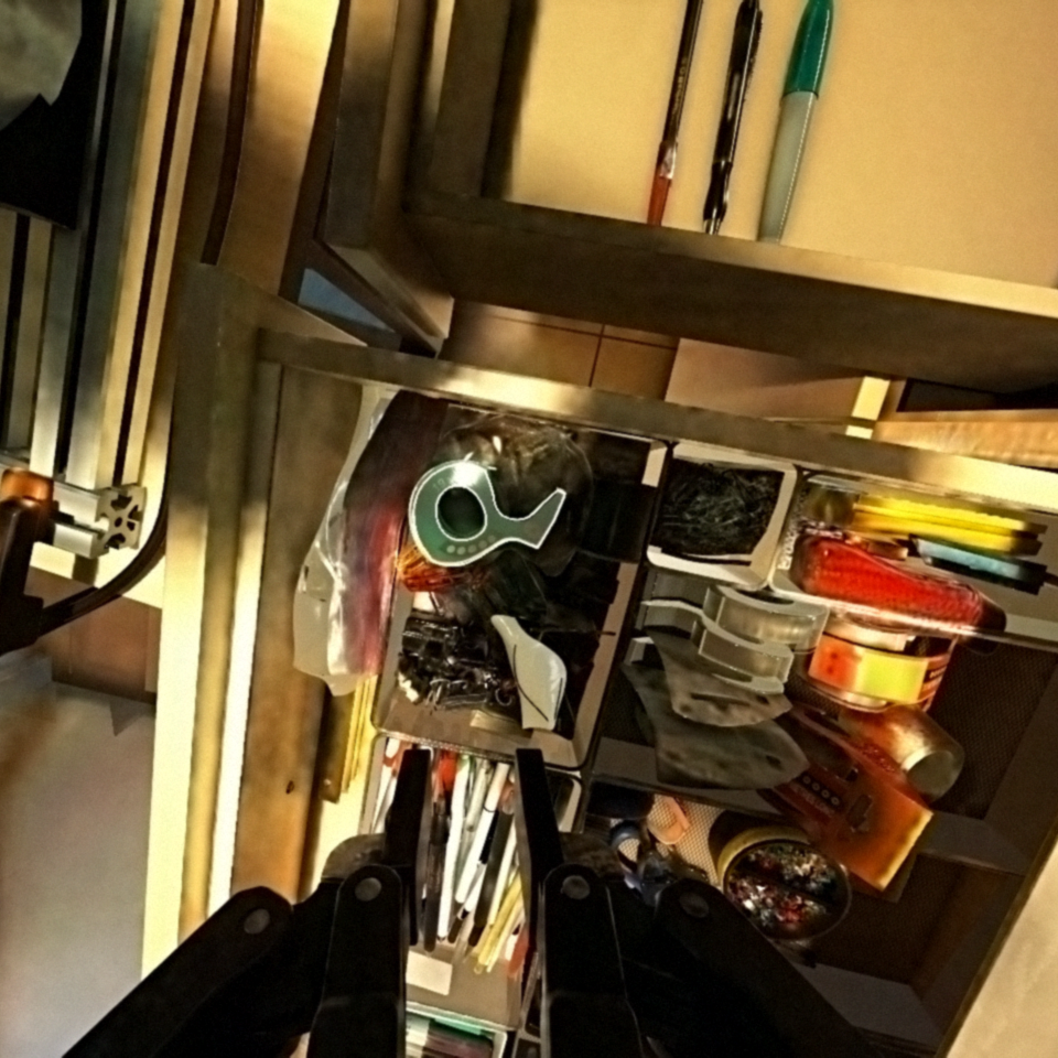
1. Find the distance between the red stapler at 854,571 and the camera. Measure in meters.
0.306 m.
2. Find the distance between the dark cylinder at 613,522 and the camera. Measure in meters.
0.304 m.
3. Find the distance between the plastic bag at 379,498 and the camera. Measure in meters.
0.311 m.
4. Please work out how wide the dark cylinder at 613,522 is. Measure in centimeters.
My estimate is 3.6 cm.
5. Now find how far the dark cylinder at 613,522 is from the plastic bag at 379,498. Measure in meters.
Approximately 0.139 m.
